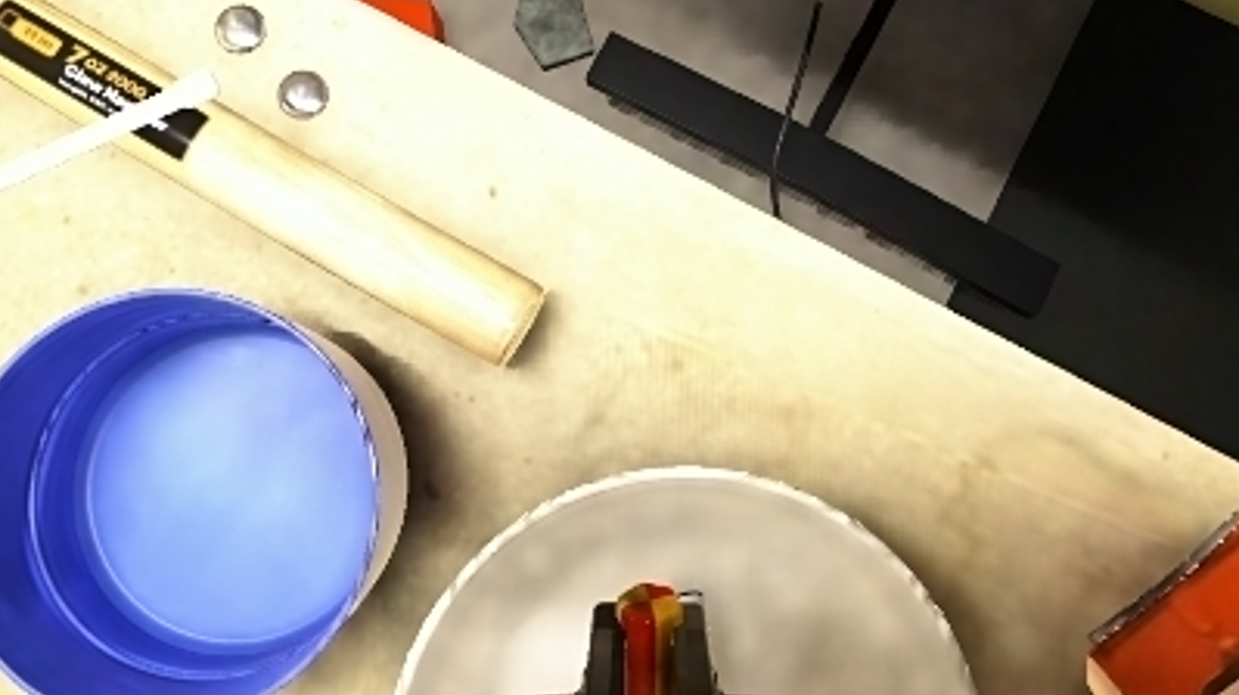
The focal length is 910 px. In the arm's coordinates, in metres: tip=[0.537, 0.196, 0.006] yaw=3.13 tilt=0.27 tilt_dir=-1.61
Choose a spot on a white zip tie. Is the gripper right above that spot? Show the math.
White zip tie: at (138, 116)
Where the gripper would land: (644, 565)
Offset right in the image ≈ -0.124 m
Offset up in the image ≈ 0.117 m
Image right, in the arm's axes = (cos(yaw), sin(yaw)) = (cos(3.13), sin(3.13)) = (-1.000, 0.012)
Image up, in the arm's axes = (-sin(yaw), cos(yaw)) = (-0.012, -1.000)
Move = offset right × image right + offset up × image up = -0.124 × (-1.000, 0.012) + 0.117 × (-0.012, -1.000) = (0.123, -0.118) m
Target = tip + move = (0.537, 0.196) + (0.123, -0.118) = (0.660, 0.078) m
Distance to move = √(0.123² + (-0.118)²) = 0.170 m
Lined up (within 0.02 m)? 0.170 ≥ 0.02, so no
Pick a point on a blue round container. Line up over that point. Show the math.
Blue round container: at (184, 454)
Where the gripper would land: (644, 565)
Offset right in the image ≈ -0.136 m
Offset up in the image ≈ 0.031 m
Image right, in the arm's axes = (cos(yaw), sin(yaw)) = (cos(3.13), sin(3.13)) = (-1.000, 0.012)
Image up, in the arm's axes = (-sin(yaw), cos(yaw)) = (-0.012, -1.000)
Move = offset right × image right + offset up × image up = -0.136 × (-1.000, 0.012) + 0.031 × (-0.012, -1.000) = (0.136, -0.033) m
Target = tip + move = (0.537, 0.196) + (0.136, -0.033) = (0.673, 0.163) m
Distance to move = √(0.136² + (-0.033)²) = 0.140 m
Lined up to begin with (within 0.02 m)? 0.140 ≥ 0.02, so no
